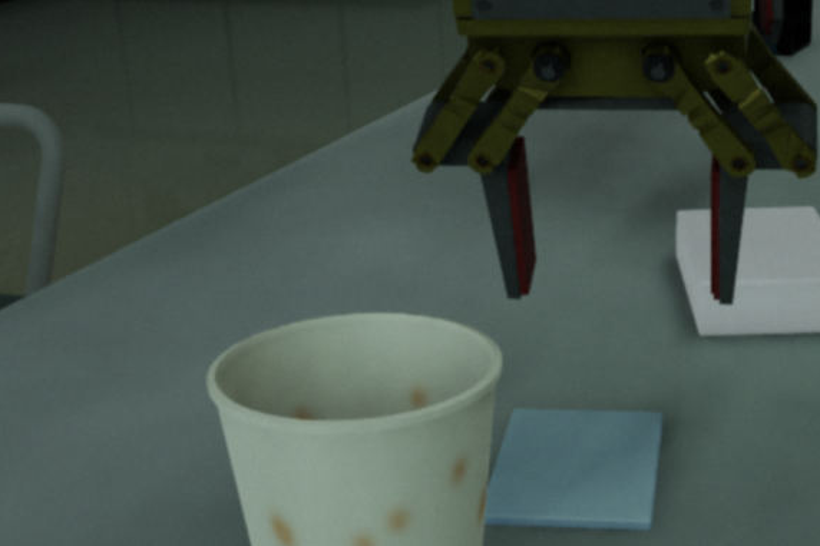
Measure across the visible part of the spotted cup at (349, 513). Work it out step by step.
Physical size ≈ 6.3 cm
Endpoints: (249, 540), (488, 477)
Size in pixels = sqrt((488 - 249)^2 + (540 - 477)^2) = 247 px
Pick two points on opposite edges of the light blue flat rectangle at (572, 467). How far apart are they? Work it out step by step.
Physical size ≈ 5.5 cm
Endpoints: (494, 465), (656, 471)
Size in pixels = sqrt((656 - 494)^2 + (471 - 465)^2) = 162 px
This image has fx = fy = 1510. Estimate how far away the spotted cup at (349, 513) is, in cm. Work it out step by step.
Depth = focal length * physical size / size in pixels = 1510 * 6.3 / 247 = 38.5 cm
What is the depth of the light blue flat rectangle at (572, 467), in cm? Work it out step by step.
Depth = focal length * physical size / size in pixels = 1510 * 5.5 / 162 = 51.3 cm
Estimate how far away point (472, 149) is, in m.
0.507
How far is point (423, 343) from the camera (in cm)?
42.2
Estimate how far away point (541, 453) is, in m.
0.530
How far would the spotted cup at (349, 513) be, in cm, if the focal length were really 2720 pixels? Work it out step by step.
Depth = focal length * physical size / size in pixels = 2720 * 6.3 / 247 = 69.4 cm
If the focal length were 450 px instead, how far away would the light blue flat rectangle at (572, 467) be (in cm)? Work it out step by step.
Depth = focal length * physical size / size in pixels = 450 * 5.5 / 162 = 15.3 cm
